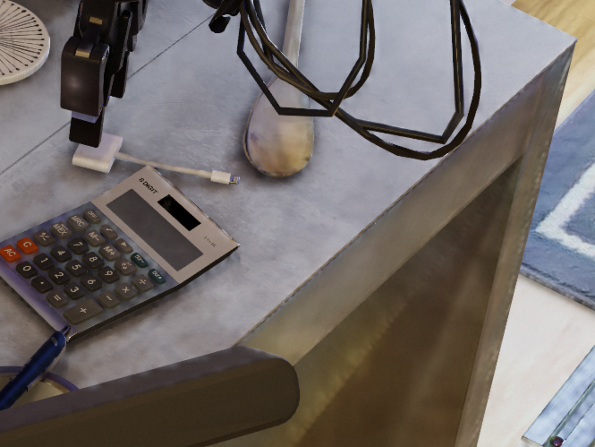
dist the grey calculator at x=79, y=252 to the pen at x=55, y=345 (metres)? 0.12 m
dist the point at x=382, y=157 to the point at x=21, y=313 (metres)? 0.32 m
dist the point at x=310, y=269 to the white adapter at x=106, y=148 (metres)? 0.17 m
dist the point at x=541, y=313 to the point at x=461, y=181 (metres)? 1.01 m
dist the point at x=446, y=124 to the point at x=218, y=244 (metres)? 0.25 m
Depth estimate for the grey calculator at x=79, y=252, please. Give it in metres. 1.86 m
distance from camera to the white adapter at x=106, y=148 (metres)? 1.96 m
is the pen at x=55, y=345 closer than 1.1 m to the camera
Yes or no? No
